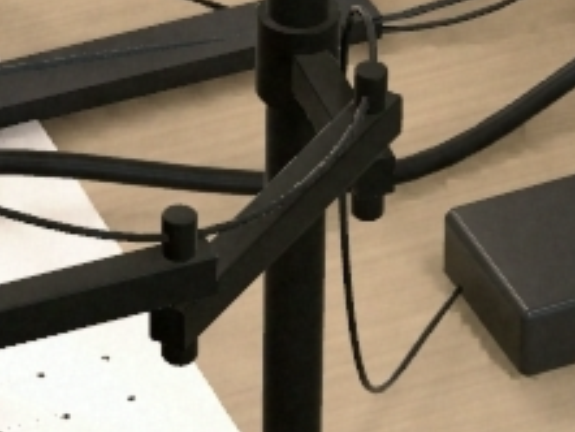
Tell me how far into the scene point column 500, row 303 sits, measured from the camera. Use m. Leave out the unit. 2.95
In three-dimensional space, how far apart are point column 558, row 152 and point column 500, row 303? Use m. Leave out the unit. 0.20
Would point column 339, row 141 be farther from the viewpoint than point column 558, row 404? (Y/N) N
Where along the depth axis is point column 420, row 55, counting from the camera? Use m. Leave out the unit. 3.21
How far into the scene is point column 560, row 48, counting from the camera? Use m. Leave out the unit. 3.21
